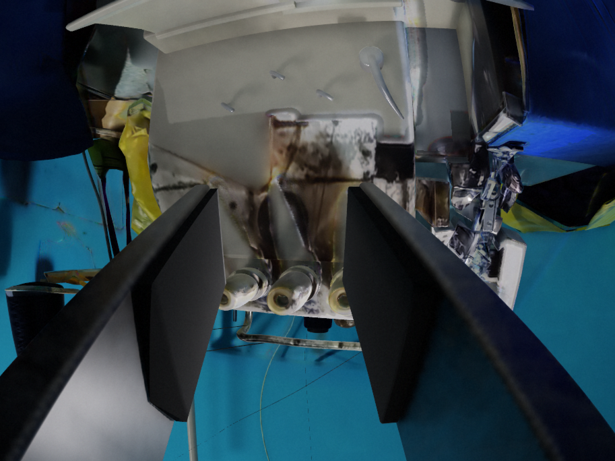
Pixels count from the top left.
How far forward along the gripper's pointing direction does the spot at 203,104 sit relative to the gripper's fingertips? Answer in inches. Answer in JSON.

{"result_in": 5}

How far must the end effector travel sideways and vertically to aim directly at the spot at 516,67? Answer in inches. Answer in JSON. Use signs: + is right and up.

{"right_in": 4, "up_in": 2}

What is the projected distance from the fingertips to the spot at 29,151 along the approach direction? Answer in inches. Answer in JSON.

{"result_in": 10}

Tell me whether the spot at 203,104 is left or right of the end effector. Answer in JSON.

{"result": "left"}

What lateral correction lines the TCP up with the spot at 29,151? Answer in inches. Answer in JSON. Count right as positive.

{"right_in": -12}

